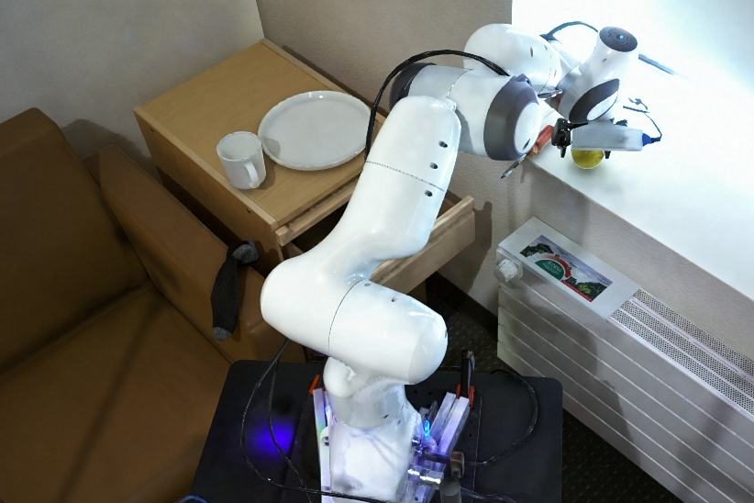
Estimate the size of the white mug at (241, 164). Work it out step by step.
Real size ≈ 12.3 cm
Edges: (235, 132), (247, 188)
Size in the image = √((247 − 235)² + (188 − 132)²) = 57 px
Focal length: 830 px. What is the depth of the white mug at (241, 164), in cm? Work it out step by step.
Depth = focal length × real size / size in the image = 830 × 12.3 / 57 = 179.1 cm
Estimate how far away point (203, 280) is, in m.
1.693
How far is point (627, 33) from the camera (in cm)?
144.2
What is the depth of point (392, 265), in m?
1.756
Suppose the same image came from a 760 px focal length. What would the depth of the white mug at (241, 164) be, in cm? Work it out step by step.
Depth = focal length × real size / size in the image = 760 × 12.3 / 57 = 164.0 cm
